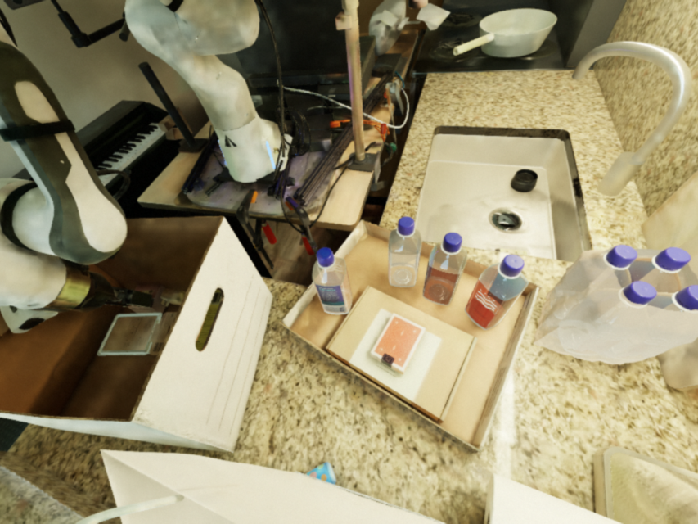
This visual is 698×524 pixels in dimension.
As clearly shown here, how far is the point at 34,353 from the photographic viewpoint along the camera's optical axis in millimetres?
524

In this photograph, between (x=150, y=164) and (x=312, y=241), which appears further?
(x=150, y=164)

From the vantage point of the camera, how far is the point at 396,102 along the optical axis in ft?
3.259

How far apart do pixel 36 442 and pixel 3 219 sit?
0.478m

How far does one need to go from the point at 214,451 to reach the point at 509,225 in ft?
3.152

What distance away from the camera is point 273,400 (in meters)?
0.548

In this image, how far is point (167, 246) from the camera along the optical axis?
55.8cm

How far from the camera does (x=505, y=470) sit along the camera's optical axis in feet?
1.508

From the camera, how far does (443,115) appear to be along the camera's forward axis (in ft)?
3.445

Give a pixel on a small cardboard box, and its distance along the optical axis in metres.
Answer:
(430, 376), 0.520 metres

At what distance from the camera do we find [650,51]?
0.585m

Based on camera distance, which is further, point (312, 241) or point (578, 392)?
point (312, 241)

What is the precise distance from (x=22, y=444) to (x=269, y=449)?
501 mm

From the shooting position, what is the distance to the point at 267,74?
0.997 meters

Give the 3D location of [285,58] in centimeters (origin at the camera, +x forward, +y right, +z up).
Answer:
(92.9, -20.6, 64.8)

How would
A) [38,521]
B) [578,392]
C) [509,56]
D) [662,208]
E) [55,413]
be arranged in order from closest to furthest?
[38,521], [578,392], [55,413], [662,208], [509,56]

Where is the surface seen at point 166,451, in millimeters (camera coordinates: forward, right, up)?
(513, -329, -339)

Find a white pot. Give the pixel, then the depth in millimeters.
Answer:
[535, 27], 1255 millimeters

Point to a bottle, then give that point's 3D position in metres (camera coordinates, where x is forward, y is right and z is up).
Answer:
[499, 282], at (0.483, 0.238, -0.033)

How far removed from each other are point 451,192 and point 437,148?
0.620 ft
